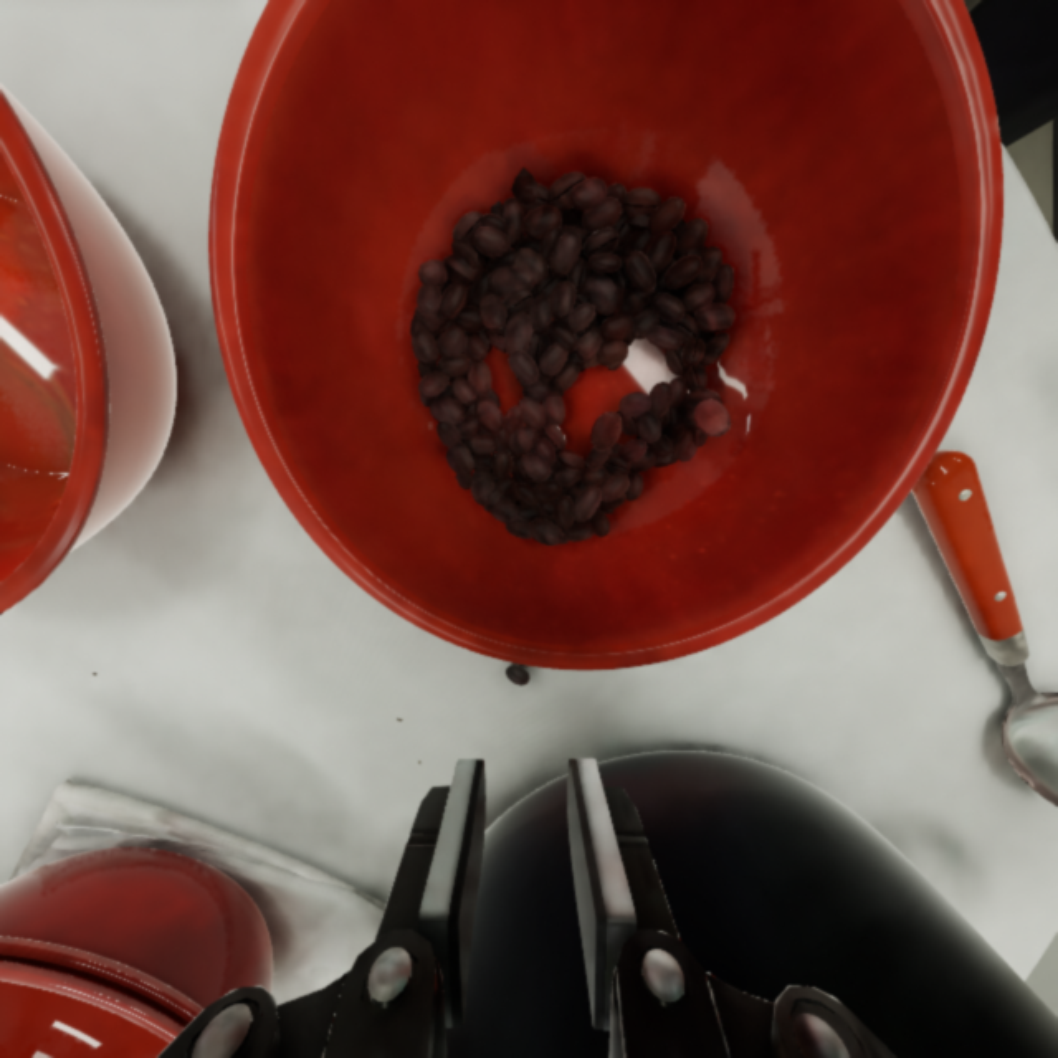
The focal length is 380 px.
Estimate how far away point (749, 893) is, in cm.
11.2
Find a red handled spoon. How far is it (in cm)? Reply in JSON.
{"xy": [1032, 748], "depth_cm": 17.2}
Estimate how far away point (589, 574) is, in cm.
12.4
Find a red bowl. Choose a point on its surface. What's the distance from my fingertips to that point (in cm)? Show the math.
Where the fingertips would meet: pixel (529, 787), depth ~ 9.7 cm
Red bowl: pixel (880, 207), depth ~ 8.6 cm
Ahead = object depth - fingertip depth = 8.6 - 9.7 = -1.1 cm
Right of the fingertips ~ 8.0 cm
Down from the fingertips ~ -14.0 cm
Straight-line distance = sqrt(ahead**2 + right**2 + down**2) = sqrt((-1.1)**2 + 8.0**2 + (-14.0)**2) = 16.2 cm
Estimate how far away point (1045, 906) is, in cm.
20.6
